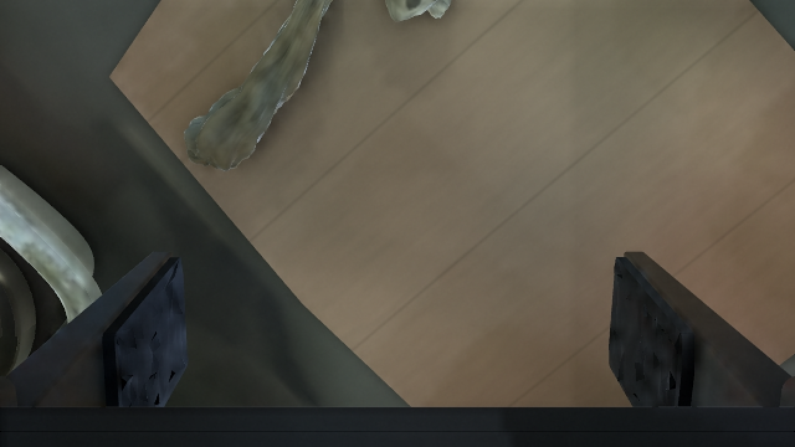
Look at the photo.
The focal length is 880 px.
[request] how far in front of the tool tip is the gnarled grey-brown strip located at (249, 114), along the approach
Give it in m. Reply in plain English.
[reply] Approximately 0.372 m.
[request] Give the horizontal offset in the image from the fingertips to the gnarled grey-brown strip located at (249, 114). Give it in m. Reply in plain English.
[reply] Approximately 0.092 m to the left.
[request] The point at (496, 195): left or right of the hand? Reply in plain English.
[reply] My answer: right.
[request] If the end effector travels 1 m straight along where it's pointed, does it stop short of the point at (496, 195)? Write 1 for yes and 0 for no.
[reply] 0
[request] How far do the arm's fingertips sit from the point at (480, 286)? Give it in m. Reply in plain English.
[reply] The gap is 0.433 m.
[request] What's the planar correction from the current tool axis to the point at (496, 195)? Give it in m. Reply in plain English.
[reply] The alignment correction needed for the point at (496, 195) in gripper coordinates is 0.067 m to the right and 0.067 m down.
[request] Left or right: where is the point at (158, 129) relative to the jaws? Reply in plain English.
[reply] Left.
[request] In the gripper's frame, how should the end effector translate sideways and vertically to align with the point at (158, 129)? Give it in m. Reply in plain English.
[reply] It's 0.161 m to the left and 0.023 m down.
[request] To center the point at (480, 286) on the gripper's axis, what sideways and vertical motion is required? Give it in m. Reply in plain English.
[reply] Aligning the claw with the point at (480, 286) in the end effector's frame takes 0.057 m to the right and 0.130 m down.
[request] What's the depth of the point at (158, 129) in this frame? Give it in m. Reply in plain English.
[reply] 0.591 m from the camera.
